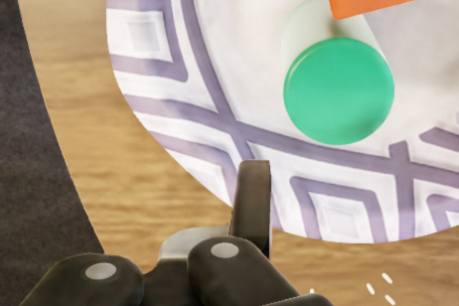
Compared with the fingertips, the green cylinder sits off to the side by 10 millimeters to the left.
Using the gripper's own axes, the move from the fingertips to the spot at pixel x=301, y=200 is 20 millimeters to the left, 31 millimeters down and 61 millimeters forward.
The depth at the spot at pixel x=30, y=1 is 246 millimeters.
Depth aside, aligning with the spot at pixel x=30, y=1 needs a move of 107 millimeters to the left and 25 millimeters up.
